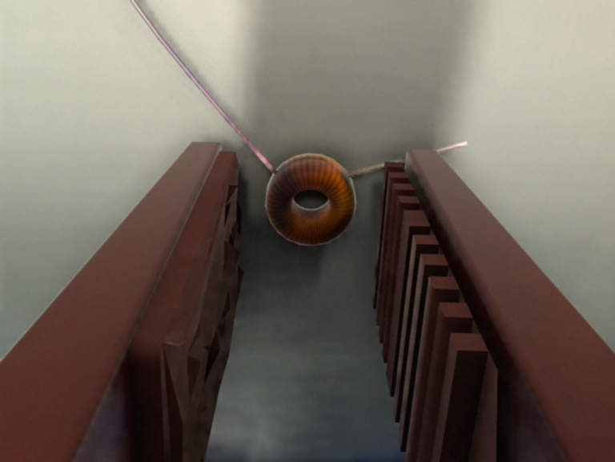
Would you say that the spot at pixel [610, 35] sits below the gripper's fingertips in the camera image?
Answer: no
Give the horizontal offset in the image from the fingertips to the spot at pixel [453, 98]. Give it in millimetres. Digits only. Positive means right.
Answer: 19
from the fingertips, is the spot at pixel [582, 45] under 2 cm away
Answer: no
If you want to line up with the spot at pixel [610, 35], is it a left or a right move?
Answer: right
